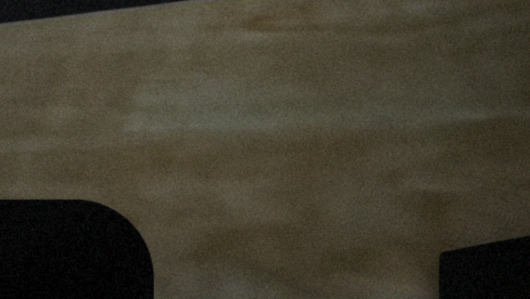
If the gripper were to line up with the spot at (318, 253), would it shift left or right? Right
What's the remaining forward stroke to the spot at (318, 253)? Approximately 2.5 cm
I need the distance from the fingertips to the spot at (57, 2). Approximately 18.4 cm
